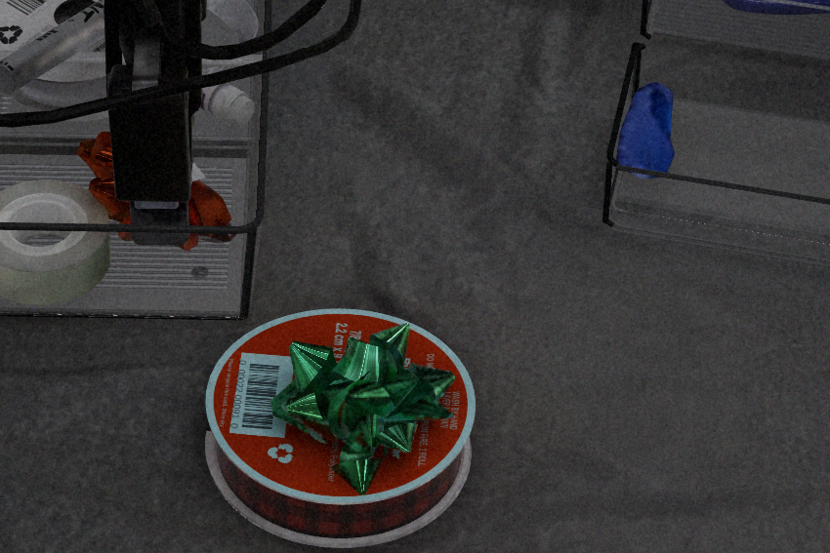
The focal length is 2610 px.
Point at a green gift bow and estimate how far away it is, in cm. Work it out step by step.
Pixel: (383, 403)
Endpoints: (309, 435), (407, 347)
Apparent size = √((407 − 309)² + (435 − 347)²) = 132 px
Actual size ≈ 4.8 cm
Distance from the camera = focal length × actual size ÷ apparent size = 2610 × 4.8 ÷ 132 = 94.9 cm
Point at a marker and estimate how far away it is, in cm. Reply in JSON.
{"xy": [62, 48], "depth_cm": 105.2}
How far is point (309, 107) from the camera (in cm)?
111.7
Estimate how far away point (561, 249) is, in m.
1.06
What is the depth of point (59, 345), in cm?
102.0
